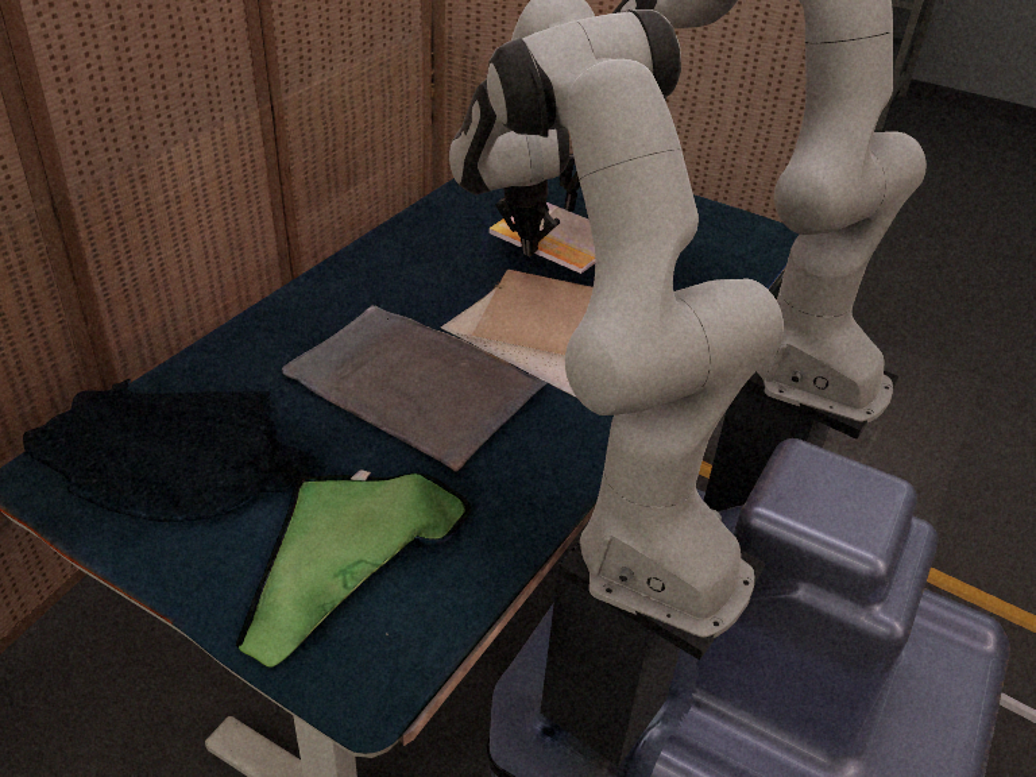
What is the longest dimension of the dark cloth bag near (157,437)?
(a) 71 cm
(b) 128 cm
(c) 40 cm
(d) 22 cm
(c) 40 cm

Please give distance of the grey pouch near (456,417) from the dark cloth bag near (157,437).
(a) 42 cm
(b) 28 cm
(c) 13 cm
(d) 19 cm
(a) 42 cm

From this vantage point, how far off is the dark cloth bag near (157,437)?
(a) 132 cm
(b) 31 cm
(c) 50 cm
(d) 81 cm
(a) 132 cm

